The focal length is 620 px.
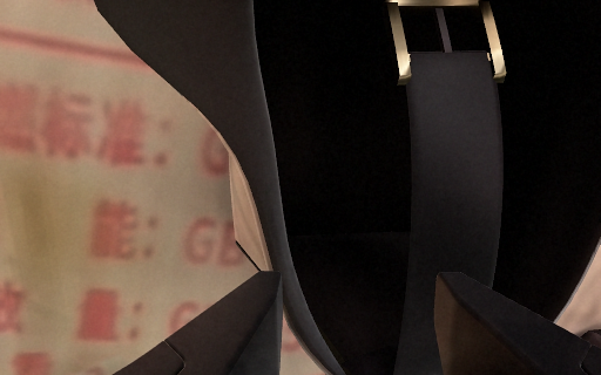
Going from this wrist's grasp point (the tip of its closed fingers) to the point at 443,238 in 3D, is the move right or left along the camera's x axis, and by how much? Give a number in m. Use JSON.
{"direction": "right", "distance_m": 0.026}

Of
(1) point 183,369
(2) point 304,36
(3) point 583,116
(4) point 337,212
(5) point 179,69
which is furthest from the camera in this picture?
(4) point 337,212

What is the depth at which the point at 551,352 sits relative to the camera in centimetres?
7.4

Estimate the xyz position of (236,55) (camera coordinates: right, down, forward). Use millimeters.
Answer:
(-16, -33, 153)

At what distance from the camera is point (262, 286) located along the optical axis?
0.100 metres

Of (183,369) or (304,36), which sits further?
(304,36)

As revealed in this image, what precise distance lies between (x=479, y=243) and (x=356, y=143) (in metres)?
0.130

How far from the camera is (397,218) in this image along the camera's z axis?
0.295m

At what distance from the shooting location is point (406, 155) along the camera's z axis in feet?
0.885

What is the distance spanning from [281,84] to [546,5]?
0.103 m

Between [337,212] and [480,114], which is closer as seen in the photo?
[480,114]

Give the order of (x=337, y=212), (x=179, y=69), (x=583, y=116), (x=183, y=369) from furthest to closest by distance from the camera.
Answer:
1. (x=337, y=212)
2. (x=583, y=116)
3. (x=179, y=69)
4. (x=183, y=369)

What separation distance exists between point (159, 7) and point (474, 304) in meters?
0.089

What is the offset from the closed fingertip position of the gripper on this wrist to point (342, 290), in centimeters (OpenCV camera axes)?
(0.5, 1.8, 12.1)

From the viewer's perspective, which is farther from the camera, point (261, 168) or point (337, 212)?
point (337, 212)

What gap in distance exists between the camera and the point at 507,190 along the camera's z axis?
237 millimetres

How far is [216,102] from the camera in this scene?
0.462 ft

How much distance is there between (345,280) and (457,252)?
8.6 cm

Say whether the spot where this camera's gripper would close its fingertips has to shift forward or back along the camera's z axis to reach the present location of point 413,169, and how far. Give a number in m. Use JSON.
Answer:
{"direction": "forward", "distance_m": 0.040}

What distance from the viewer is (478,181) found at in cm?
15.3

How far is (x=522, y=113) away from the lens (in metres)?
0.232

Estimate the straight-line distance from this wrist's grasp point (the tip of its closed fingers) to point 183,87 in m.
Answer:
0.060

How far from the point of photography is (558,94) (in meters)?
0.204

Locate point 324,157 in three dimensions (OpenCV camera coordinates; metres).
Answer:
(0.011, -0.013, 0.272)

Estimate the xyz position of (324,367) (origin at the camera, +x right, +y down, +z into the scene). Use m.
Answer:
(0.007, 0.052, 0.178)

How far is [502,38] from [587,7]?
0.068 m
